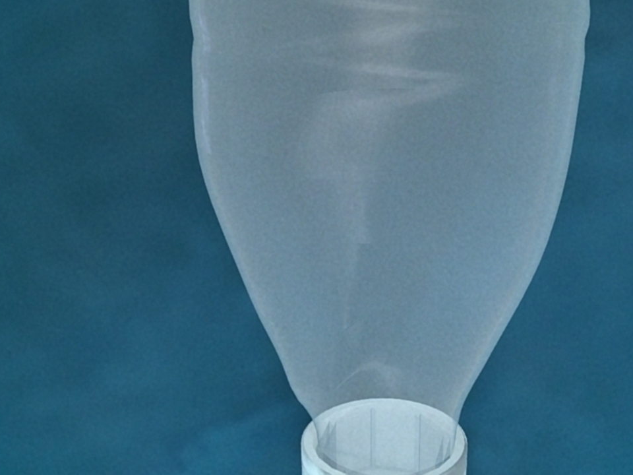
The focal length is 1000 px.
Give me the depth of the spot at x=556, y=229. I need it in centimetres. 21.1 cm
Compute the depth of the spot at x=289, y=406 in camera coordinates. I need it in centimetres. 22.8 cm
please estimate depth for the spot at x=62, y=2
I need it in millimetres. 197 mm
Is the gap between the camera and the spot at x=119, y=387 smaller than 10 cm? No
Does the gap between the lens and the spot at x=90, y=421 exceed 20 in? No
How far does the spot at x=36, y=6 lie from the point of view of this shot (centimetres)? 19.8 cm
